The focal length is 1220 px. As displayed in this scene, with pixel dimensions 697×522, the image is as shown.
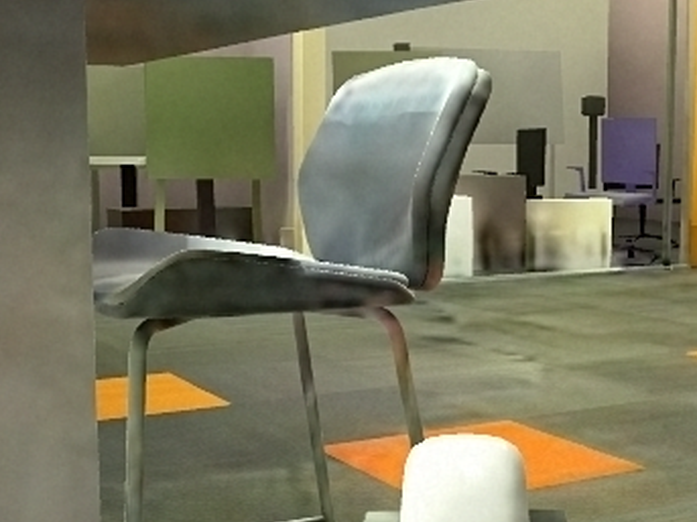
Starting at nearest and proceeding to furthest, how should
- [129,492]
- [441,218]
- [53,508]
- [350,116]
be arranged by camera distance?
[53,508] → [129,492] → [441,218] → [350,116]

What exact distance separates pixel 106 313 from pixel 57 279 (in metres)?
0.372

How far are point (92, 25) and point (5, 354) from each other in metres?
0.516

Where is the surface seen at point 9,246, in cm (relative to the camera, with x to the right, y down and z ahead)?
(-30.5, -1.2, 113.4)

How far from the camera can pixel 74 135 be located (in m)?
1.152

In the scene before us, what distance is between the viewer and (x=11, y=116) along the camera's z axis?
112.6 cm

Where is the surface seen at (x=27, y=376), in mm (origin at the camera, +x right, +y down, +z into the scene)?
(-294, 107, 1150)

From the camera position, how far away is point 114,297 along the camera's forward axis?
59.33 inches

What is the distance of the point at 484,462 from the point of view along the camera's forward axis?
15.6cm

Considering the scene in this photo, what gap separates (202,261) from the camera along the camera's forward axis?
148.6 centimetres

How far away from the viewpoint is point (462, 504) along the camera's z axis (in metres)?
0.149

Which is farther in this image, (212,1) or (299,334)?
(299,334)

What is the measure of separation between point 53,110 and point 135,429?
1.639ft

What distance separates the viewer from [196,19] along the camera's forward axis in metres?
1.435

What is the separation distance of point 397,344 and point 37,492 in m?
0.603

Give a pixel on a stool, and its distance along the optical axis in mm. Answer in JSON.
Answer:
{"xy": [415, 122], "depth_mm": 1744}

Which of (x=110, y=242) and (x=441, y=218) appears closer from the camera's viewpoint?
(x=441, y=218)

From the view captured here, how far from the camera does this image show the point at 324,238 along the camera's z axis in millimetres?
1962
